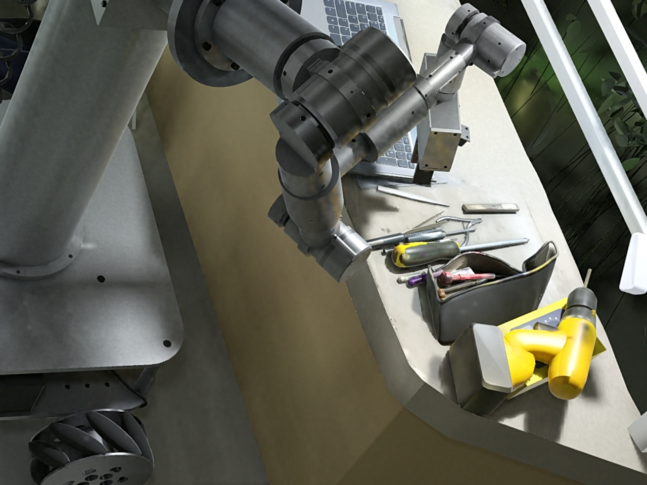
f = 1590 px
Pixel (52, 122) — depth? A rough figure will do. 207 centimeters.
How far away does the narrow blade case near (510, 207) sit from the point where this was shot? A rough figure will do. 244 centimeters.
In this picture, how far from the camera is pixel (184, 414)? A rough figure will do. 265 centimeters.
